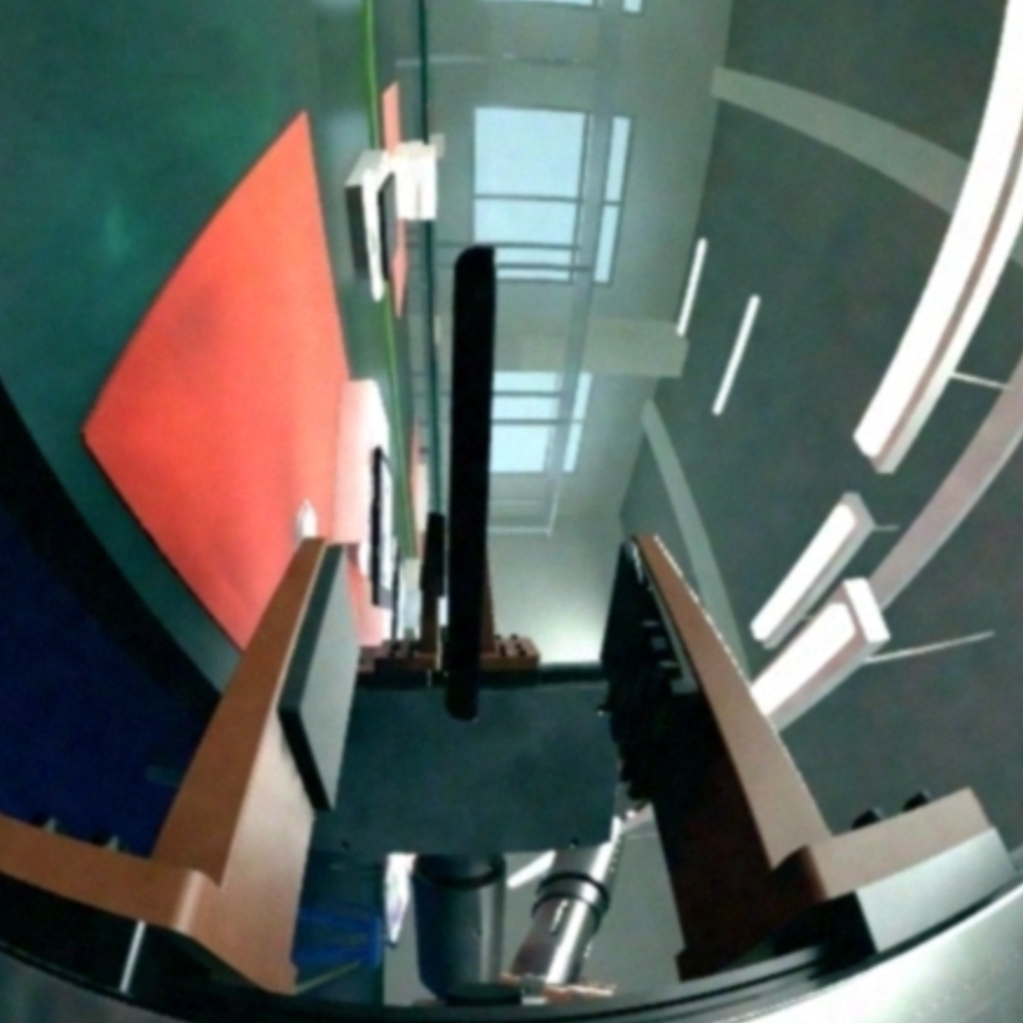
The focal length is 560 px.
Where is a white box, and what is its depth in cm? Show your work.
Position in the image: (368, 424)
Endpoints: (355, 566), (366, 379)
Size in pixels = √((366 - 355)² + (566 - 379)²) = 187 px
Physical size ≈ 20.1 cm
Distance = focal length · physical size / size in pixels = 560 · 20.1 / 187 = 60.2 cm
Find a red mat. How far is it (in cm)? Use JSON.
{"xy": [249, 422], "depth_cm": 29.9}
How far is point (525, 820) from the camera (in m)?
0.223
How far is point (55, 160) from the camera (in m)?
0.112
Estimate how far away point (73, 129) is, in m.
0.116
